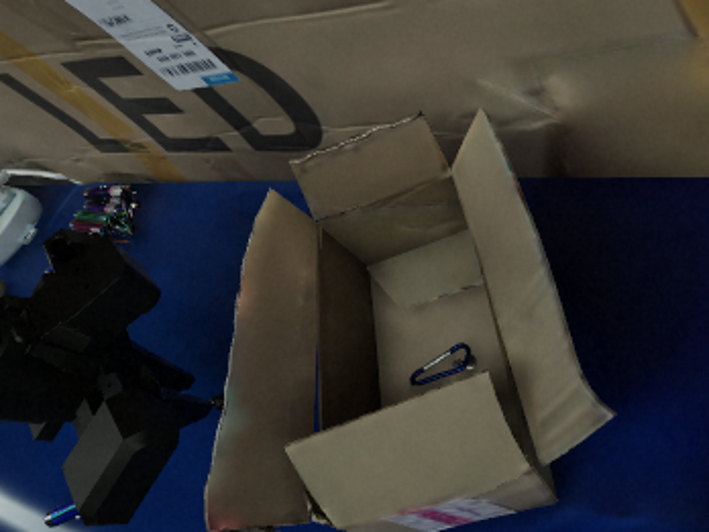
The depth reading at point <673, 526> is 29 centimetres.
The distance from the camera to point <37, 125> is 68 centimetres.
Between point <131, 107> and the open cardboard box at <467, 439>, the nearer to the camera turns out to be the open cardboard box at <467, 439>.
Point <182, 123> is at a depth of 55 centimetres.
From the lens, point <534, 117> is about 38 centimetres away.
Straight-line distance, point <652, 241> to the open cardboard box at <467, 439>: 18 centimetres.
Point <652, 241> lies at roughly 36 centimetres from the camera.
